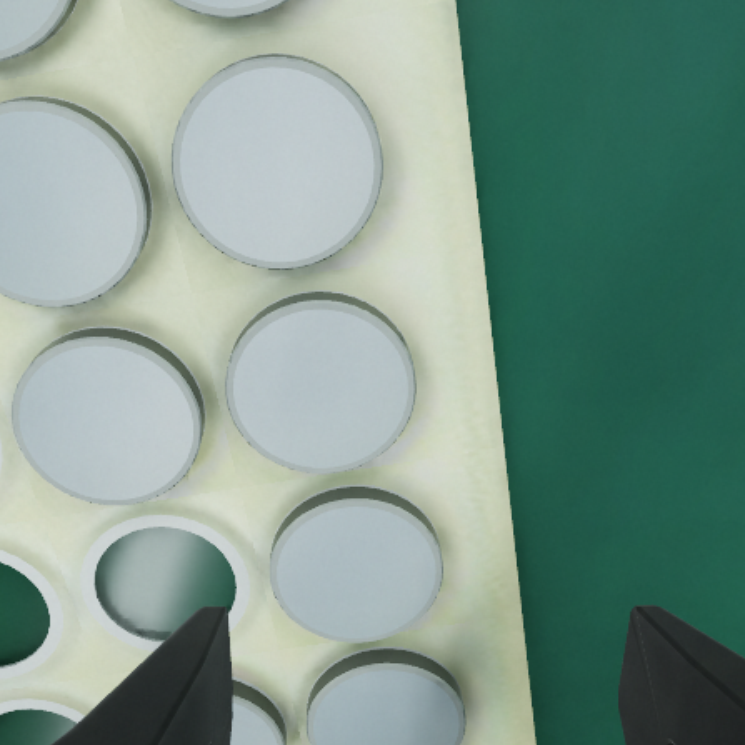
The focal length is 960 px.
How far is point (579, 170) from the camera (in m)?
0.13
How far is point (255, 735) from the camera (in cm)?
16.1
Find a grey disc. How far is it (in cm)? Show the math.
Pixel: (355, 540)
Edge pixels: (270, 565), (442, 565)
Span in the image = 442 - 270 = 172 px
True span ≈ 2.7 cm
Distance from the camera = focal length × true span / span in the image = 960 × 2.7 / 172 = 15.1 cm
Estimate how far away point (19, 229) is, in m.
0.12
